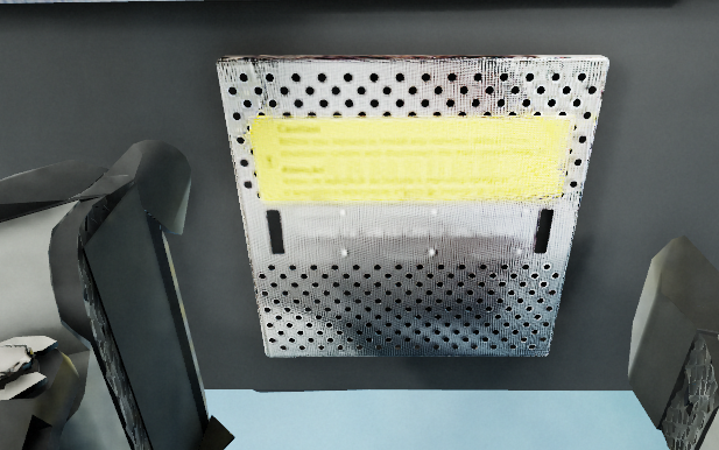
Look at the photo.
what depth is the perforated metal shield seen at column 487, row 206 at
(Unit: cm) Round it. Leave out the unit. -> 11
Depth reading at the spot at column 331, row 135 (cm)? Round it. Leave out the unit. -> 10
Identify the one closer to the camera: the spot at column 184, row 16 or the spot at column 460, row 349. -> spot at column 184, row 16
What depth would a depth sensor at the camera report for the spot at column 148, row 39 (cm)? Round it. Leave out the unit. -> 10
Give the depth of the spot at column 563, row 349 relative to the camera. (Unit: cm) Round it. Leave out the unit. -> 13
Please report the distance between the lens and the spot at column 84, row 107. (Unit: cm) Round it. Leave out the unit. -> 11
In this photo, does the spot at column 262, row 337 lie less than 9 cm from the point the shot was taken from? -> no
